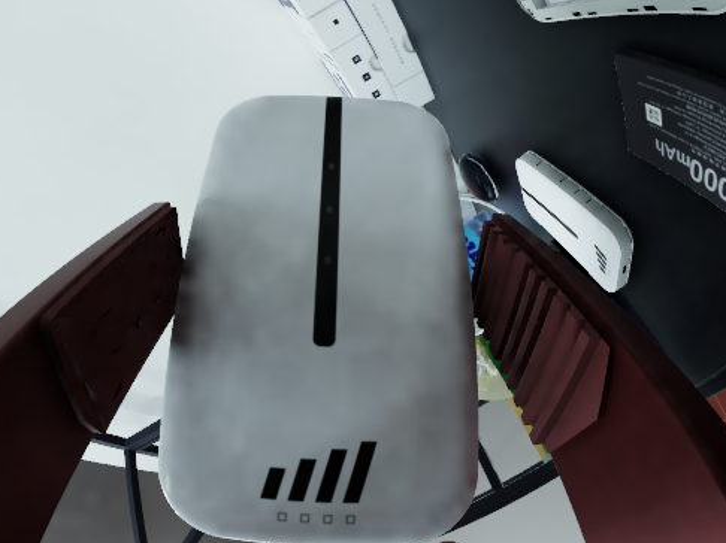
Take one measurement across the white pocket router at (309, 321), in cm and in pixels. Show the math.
True span ~ 6.0 cm
Endpoints: (173, 321), (475, 321)
Span in the image = 475 - 173 = 302 px
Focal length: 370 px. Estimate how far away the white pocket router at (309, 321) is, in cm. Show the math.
Depth = focal length * true span / span in the image = 370 * 6.0 / 302 = 7.4 cm
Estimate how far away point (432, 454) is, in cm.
6.0
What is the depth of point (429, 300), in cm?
7.1
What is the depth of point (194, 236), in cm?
7.6
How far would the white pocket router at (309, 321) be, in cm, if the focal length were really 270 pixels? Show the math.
Depth = focal length * true span / span in the image = 270 * 6.0 / 302 = 5.4 cm
